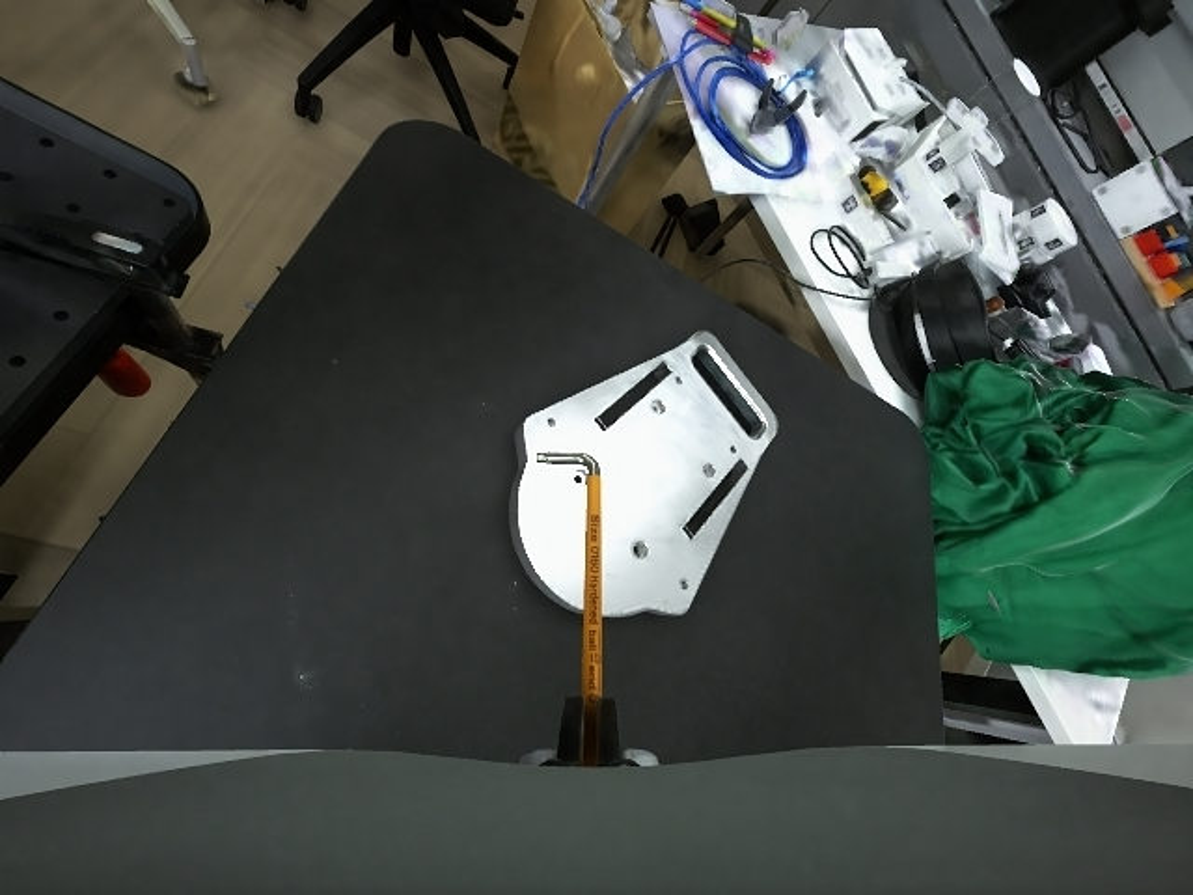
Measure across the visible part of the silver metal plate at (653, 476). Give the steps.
Real size ≈ 18.0 cm
Opposite edges: (596, 384), (698, 589)
Size in the image = sqrt((698 - 596)^2 + (589 - 384)^2) = 229 px
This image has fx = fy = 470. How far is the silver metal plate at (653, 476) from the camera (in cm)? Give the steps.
Distance = focal length * real size / size in the image = 470 * 18.0 / 229 = 36.9 cm
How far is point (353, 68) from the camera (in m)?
1.273
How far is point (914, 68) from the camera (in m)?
1.017
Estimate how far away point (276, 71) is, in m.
1.172
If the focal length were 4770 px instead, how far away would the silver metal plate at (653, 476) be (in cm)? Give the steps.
Distance = focal length * real size / size in the image = 4770 * 18.0 / 229 = 374.9 cm
